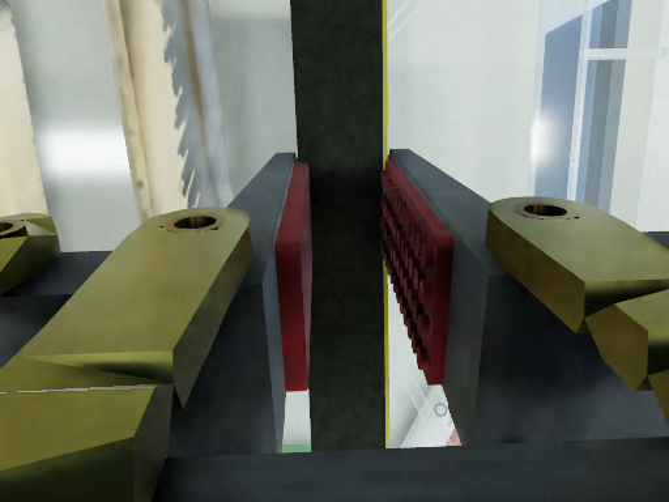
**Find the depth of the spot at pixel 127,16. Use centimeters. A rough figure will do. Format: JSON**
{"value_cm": 8}

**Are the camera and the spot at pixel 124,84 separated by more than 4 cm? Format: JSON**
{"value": true}

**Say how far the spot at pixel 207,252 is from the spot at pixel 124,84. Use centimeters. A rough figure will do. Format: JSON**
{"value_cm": 5}

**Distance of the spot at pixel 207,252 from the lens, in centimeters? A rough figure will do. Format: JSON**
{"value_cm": 4}

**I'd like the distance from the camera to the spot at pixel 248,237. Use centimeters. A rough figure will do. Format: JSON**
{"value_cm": 5}

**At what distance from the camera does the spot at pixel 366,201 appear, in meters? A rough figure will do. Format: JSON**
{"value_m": 0.10}

